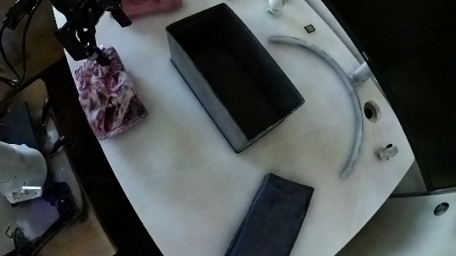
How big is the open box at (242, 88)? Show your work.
Physical size ~ 31.9 cm
Edges: (190, 15), (272, 129)
Apparent size = sqrt((272 - 190)**2 + (129 - 15)**2) = 140 px
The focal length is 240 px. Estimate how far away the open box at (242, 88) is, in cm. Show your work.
Distance from the camera = focal length * physical size / apparent size = 240 * 31.9 / 140 = 54.7 cm
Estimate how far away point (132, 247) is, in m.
1.180
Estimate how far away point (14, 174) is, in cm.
47.0
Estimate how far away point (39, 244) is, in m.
0.520
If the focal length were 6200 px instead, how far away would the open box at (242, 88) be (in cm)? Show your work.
Distance from the camera = focal length * physical size / apparent size = 6200 * 31.9 / 140 = 1412.7 cm
